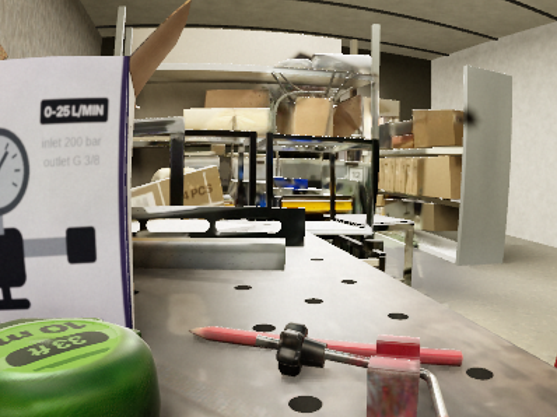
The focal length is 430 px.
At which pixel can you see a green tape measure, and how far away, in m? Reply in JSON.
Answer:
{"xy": [13, 392], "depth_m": 0.115}

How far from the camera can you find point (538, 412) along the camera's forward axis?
16.0 cm

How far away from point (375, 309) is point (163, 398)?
0.607 feet

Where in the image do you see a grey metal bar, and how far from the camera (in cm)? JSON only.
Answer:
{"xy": [223, 259], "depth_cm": 43.8}

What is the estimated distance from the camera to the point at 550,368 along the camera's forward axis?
0.664ft

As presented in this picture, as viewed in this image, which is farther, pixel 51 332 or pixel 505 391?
pixel 505 391

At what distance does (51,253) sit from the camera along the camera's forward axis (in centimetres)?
21.6

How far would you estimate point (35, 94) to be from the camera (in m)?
0.204

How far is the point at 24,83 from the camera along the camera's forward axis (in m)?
0.202

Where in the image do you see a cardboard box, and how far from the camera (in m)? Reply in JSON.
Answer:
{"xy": [4, 167], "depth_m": 0.203}

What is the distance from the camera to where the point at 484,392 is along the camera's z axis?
7.27 inches

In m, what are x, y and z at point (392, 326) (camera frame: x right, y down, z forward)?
(0.078, 0.080, 0.282)

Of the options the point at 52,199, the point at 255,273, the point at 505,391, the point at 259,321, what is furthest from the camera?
the point at 255,273

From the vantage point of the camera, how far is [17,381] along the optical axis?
118 mm

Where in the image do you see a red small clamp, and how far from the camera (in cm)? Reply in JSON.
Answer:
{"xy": [385, 375], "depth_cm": 16.1}

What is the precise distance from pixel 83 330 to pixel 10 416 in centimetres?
5.4

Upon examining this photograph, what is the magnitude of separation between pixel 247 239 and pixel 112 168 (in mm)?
240

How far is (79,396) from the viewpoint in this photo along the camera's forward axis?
123mm

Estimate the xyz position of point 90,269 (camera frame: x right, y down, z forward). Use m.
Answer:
(-0.105, 0.031, 0.224)

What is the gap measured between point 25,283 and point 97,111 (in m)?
0.102

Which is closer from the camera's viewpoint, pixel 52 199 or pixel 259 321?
pixel 52 199
